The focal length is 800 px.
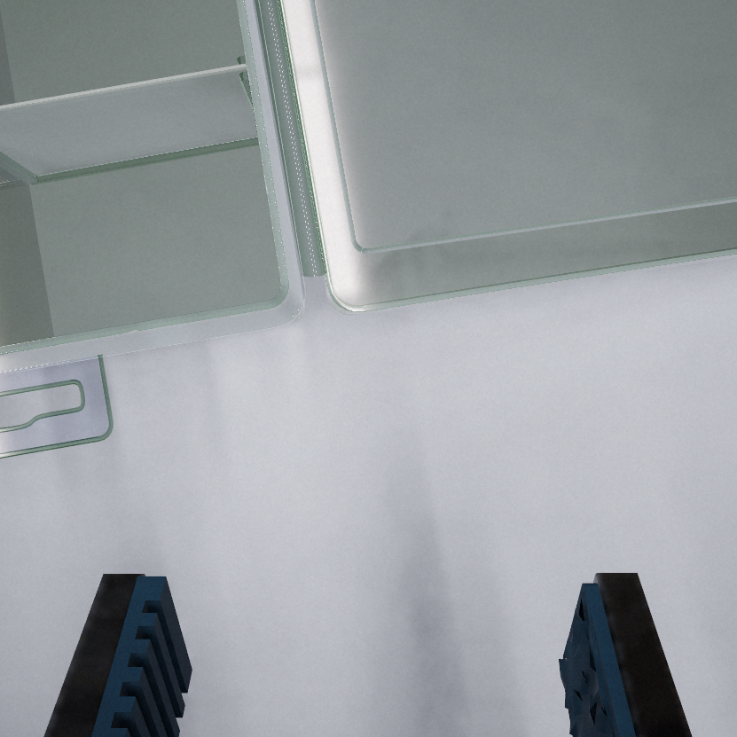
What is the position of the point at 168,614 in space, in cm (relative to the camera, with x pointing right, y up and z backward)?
(-2.8, -3.5, -11.3)

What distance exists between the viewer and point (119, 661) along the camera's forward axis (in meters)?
0.10

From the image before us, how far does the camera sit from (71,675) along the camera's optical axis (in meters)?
0.10

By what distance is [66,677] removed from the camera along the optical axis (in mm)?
100

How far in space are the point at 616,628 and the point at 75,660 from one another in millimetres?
70

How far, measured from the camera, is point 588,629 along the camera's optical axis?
0.351 feet

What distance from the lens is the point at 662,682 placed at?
0.10 meters

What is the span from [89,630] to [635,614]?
7.3 cm

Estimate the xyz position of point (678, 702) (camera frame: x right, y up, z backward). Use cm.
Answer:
(3.8, -4.1, -9.6)

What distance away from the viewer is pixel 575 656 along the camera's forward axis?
0.11 m

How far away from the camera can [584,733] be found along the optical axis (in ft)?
0.35

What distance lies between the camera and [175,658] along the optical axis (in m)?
0.12
